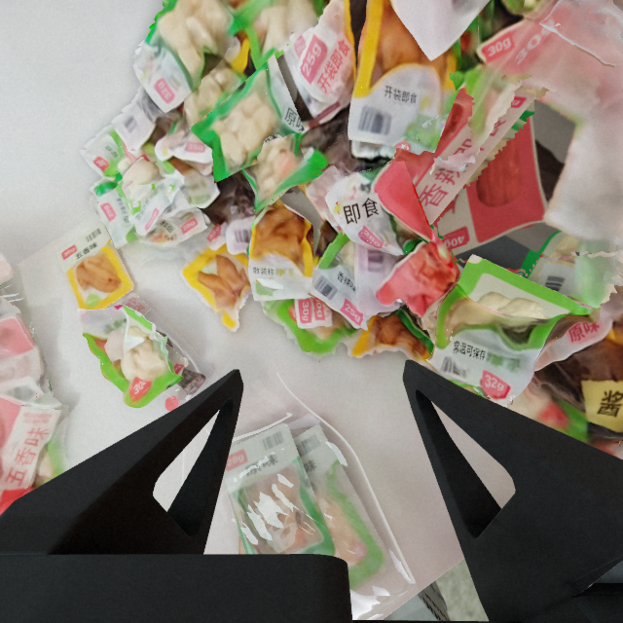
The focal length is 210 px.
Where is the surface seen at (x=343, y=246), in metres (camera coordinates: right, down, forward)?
(0.033, -0.067, 0.217)

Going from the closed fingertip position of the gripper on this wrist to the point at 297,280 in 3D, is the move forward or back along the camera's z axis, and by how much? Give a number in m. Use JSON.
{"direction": "forward", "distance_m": 0.118}

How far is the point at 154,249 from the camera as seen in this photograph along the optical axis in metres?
0.28

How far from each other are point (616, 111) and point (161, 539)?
0.33m

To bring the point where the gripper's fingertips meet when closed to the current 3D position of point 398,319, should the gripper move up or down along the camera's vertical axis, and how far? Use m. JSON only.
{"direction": "up", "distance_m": 0.025}

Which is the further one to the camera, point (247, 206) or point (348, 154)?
point (247, 206)

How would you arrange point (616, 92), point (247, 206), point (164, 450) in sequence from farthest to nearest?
point (247, 206) > point (616, 92) > point (164, 450)

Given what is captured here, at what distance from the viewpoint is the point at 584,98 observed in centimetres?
13.9

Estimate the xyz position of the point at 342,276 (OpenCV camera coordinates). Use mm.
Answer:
(31, -35, 214)

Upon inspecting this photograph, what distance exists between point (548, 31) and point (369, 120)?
146 millimetres

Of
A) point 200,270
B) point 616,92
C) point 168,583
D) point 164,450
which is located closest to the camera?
point 168,583

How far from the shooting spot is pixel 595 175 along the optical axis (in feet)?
0.44

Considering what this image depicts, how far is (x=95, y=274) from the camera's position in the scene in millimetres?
289

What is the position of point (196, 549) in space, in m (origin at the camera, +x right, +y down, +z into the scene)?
(-0.041, 0.085, 0.075)

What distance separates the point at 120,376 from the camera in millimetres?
232

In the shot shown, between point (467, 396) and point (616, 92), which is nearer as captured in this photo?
point (467, 396)

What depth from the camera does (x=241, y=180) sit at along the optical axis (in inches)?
9.76

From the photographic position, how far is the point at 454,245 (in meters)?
0.17

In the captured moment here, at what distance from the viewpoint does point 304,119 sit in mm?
203

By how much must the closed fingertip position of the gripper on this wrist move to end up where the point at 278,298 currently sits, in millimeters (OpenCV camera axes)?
(-41, -49, 119)

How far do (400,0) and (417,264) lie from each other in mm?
181

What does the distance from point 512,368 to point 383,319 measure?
110 millimetres

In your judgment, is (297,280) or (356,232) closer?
(356,232)

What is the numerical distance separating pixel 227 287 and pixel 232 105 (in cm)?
18.1

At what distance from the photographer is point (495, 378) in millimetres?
167

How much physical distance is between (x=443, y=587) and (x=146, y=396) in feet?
4.16

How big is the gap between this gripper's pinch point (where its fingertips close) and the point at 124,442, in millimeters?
80
